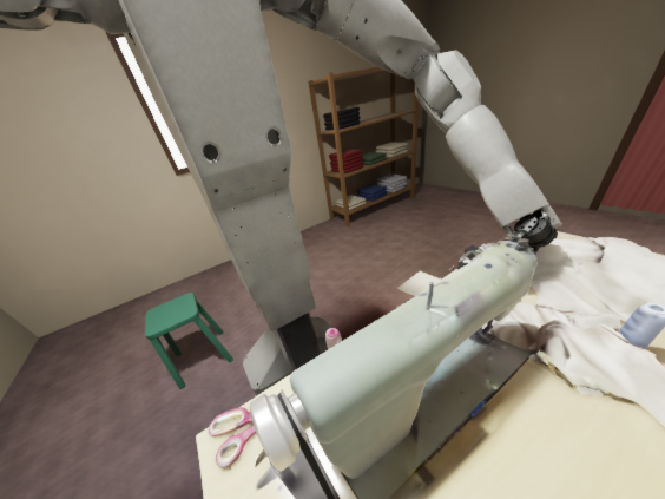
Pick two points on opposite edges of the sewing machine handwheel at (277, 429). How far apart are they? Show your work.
Actual size ≈ 3.6 cm
Edge pixels: (259, 438), (290, 424)
Apparent size = √((290 - 259)² + (438 - 424)²) = 34 px
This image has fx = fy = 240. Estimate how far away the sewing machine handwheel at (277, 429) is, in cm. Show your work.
Distance = focal length × actual size / apparent size = 240 × 3.6 / 34 = 25.4 cm
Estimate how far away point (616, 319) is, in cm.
51.1
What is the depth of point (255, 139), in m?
0.444
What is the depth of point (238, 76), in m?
0.393
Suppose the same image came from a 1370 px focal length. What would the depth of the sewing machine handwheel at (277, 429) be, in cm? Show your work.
Distance = focal length × actual size / apparent size = 1370 × 3.6 / 34 = 145.1 cm
